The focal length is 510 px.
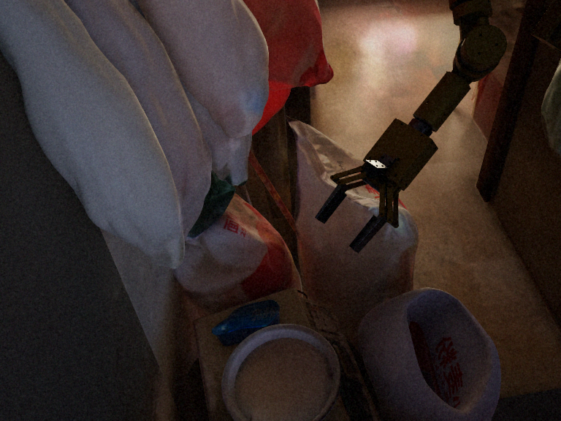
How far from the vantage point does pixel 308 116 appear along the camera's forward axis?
5.724 ft

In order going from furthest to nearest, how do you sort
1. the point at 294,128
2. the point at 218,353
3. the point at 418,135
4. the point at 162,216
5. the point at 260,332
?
the point at 294,128
the point at 218,353
the point at 260,332
the point at 418,135
the point at 162,216

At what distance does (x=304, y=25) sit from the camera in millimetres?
849

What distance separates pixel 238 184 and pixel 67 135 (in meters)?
0.43

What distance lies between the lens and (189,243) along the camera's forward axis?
1111 mm

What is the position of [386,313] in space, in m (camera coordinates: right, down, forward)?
(0.220, 0.214, 1.057)

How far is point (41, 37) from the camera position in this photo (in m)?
0.45

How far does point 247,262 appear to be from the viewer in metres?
1.14

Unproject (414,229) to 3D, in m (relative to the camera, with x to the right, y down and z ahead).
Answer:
(0.298, 0.043, 1.133)

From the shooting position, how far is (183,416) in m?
1.01

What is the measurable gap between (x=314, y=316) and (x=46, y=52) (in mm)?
768

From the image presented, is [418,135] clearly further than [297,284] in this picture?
No

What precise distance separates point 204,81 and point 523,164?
55.18 inches

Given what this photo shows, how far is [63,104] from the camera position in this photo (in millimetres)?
475

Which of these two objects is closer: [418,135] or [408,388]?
[418,135]

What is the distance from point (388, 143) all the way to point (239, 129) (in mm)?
270

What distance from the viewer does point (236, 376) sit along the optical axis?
89.5 cm
